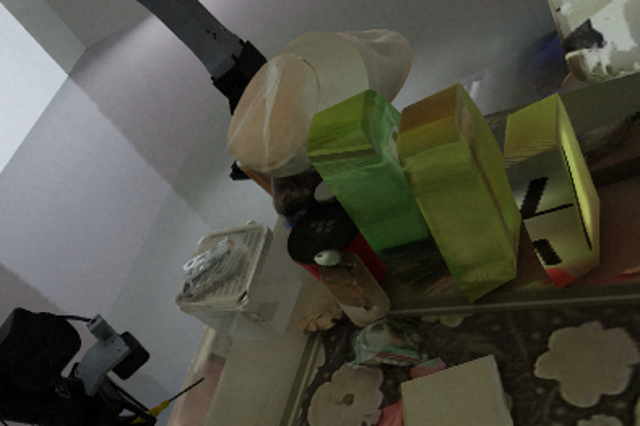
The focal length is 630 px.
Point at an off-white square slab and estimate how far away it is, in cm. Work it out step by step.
Location: (452, 400)
Edges: (404, 419), (504, 391)
Size in the image = sqrt((504 - 404)**2 + (419 - 391)**2) = 104 px
Real size ~ 9.7 cm
Distance from the camera = focal length * real size / size in the image = 630 * 9.7 / 104 = 58.8 cm
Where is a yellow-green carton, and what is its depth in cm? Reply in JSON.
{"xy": [436, 143], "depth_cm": 53.9}
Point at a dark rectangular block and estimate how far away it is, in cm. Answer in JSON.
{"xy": [619, 140], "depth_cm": 65.2}
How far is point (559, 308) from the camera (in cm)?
60.4
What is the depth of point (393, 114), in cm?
63.3
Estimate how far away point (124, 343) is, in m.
0.70
